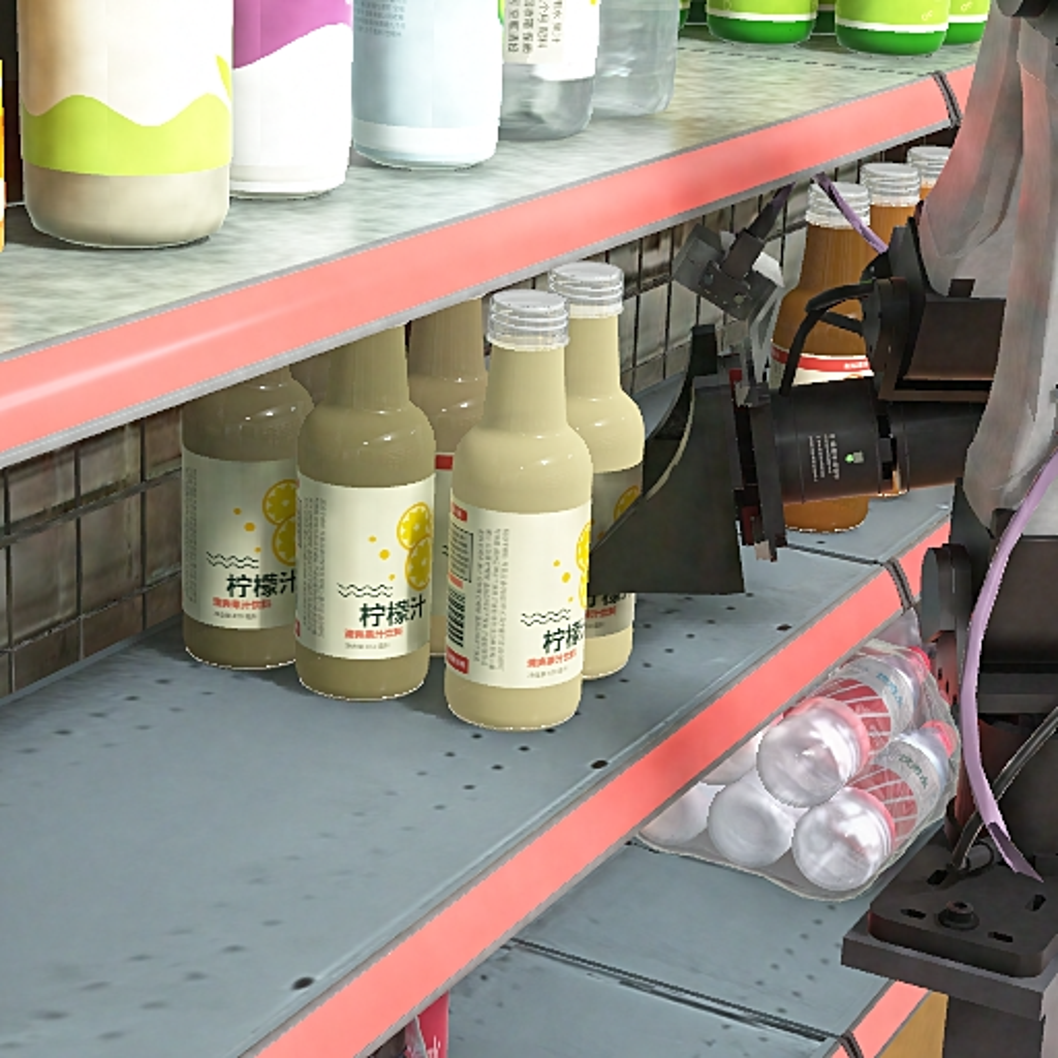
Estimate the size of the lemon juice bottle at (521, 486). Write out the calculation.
Actual size: about 18.3 cm
Edges: (510, 731), (528, 337)
Size in pixels = sqrt((528 - 510)^2 + (731 - 337)^2) = 394 px
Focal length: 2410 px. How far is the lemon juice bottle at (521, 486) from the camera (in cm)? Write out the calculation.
Depth = focal length * actual size / size in pixels = 2410 * 18.3 / 394 = 111.9 cm
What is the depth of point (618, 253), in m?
1.809
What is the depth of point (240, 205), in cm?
86.9
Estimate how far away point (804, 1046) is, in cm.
145.3
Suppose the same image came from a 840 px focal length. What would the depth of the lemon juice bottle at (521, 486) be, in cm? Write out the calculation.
Depth = focal length * actual size / size in pixels = 840 * 18.3 / 394 = 39.0 cm
